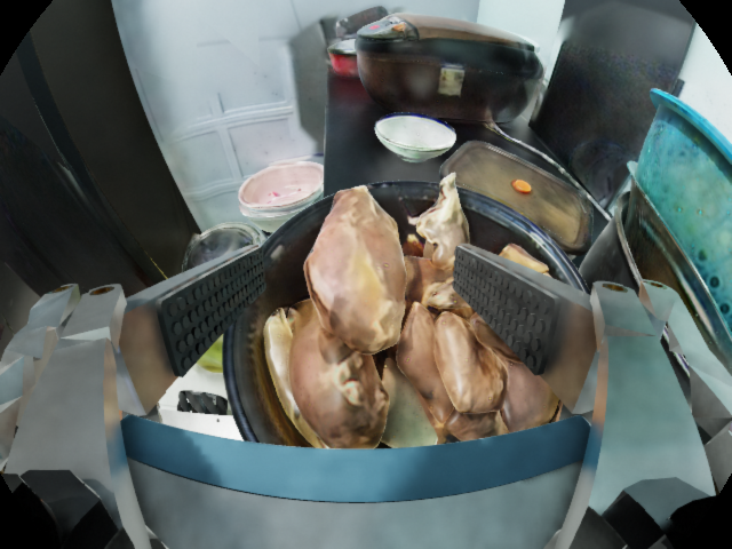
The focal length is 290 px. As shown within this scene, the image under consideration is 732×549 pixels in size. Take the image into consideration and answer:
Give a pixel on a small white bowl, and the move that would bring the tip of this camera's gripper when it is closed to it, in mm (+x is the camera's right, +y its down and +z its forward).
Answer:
[432, 137], offset (107, -206, 265)

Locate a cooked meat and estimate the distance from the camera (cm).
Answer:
[478,388], 16.3 cm

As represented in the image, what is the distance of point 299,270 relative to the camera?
243 millimetres

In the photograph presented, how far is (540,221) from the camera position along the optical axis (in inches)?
10.31

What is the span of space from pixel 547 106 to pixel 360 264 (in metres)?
0.570

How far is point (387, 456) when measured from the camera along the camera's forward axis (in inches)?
0.73

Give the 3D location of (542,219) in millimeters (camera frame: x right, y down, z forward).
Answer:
(190, -60, 264)

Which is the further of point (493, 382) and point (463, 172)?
point (463, 172)

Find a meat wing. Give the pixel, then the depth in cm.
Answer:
(451, 227), 23.5 cm

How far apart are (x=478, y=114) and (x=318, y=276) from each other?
49.1cm

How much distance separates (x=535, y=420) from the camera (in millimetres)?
169

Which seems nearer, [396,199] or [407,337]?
[407,337]

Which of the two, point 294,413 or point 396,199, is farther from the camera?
point 396,199

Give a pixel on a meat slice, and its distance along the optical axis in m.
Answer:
(427, 380), 0.187 m

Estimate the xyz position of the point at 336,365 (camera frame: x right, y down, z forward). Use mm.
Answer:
(-17, 52, 157)

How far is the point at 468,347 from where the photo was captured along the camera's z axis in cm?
17.7

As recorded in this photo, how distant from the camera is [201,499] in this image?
0.013m

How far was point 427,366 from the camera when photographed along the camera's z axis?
188 millimetres

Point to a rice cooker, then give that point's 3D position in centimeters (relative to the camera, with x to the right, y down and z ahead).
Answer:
[430, 79], at (10.8, -32.7, 39.6)

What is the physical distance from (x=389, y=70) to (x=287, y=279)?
1.336 ft

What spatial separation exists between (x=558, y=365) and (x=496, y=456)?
4.8cm

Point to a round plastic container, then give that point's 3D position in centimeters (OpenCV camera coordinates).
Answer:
(287,189), at (-30.6, -33.3, 106.1)

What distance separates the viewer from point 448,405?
0.572ft
